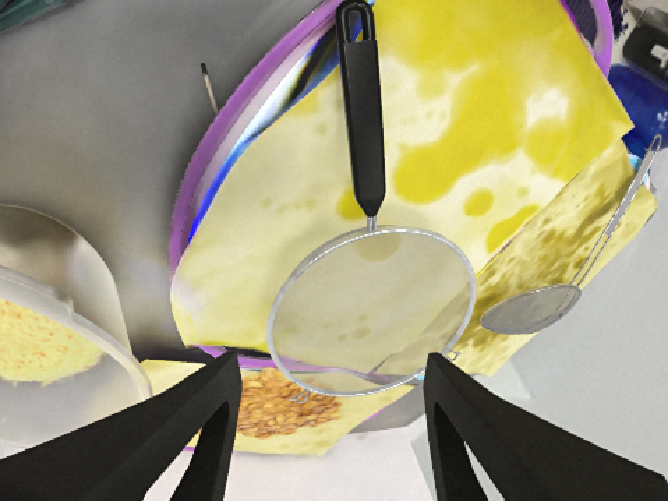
### Determine the axial distance between the fingertips and the large silver mesh strainer seen at (400, 310). Use cm. Roughly is fine.
Approx. 27 centimeters.

### Determine the axial distance between the fingertips and the green handled utensil seen at (3, 23). Use cm. Roughly is fine.
Approx. 10 centimeters.

### Determine the axial distance between the fingertips and point (442, 176). Use cm. Roughly is fine.
Approx. 26 centimeters.

### Determine the axial distance between the fingertips and the translucent plastic bowl seen at (21, 417). Use cm. Roughly is fine.
Approx. 10 centimeters.

### Determine the axial distance between the fingertips and point (156, 210). Use cm. Roughly is fine.
Approx. 20 centimeters.

